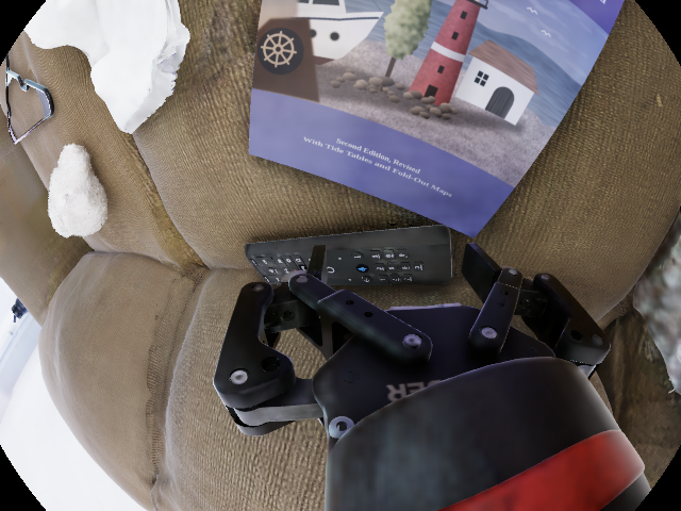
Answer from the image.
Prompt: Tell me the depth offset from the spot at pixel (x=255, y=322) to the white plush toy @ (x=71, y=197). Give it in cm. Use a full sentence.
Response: The distance from the camera to the white plush toy @ (x=71, y=197) minus the distance to the spot at pixel (x=255, y=322) comes out to 10.9 cm.

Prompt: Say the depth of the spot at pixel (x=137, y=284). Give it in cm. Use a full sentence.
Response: The distance from the camera to the spot at pixel (x=137, y=284) is 32.7 cm.

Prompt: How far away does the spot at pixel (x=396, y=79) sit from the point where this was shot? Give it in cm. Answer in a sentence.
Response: The distance between the camera and the spot at pixel (x=396, y=79) comes out to 10.3 cm.

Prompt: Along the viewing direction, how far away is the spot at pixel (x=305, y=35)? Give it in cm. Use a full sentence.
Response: The distance between the lens and the spot at pixel (x=305, y=35) is 9.5 cm.

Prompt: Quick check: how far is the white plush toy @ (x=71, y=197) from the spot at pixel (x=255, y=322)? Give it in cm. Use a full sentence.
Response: The estimated distance from the spot at pixel (x=255, y=322) to the white plush toy @ (x=71, y=197) is 32.1 cm.

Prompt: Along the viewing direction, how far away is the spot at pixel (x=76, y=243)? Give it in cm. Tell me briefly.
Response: The depth of the spot at pixel (x=76, y=243) is 48.5 cm.

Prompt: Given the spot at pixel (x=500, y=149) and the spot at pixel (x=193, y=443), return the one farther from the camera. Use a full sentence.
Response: Ranking the spot at pixel (x=500, y=149) and the spot at pixel (x=193, y=443) by depth, the farther comes out as the spot at pixel (x=193, y=443).

